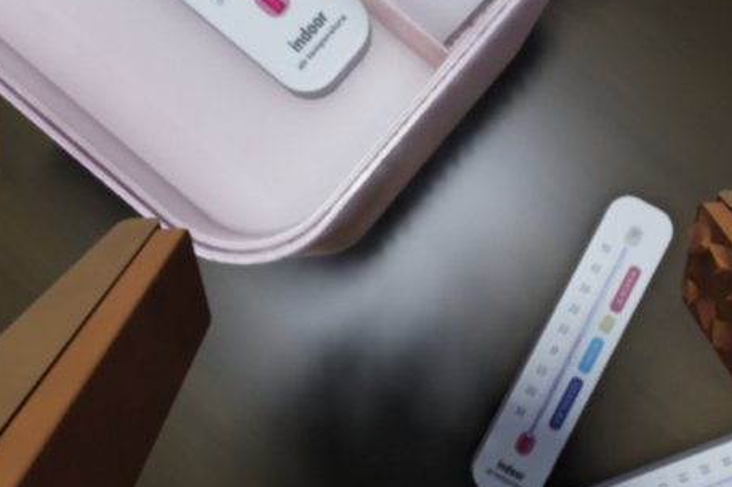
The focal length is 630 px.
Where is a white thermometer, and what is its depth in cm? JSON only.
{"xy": [563, 358], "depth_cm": 27.2}
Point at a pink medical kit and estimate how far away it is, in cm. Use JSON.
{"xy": [245, 257], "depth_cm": 14.9}
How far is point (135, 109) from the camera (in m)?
0.17
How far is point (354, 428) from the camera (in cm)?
27.8
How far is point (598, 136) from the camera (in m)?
0.29
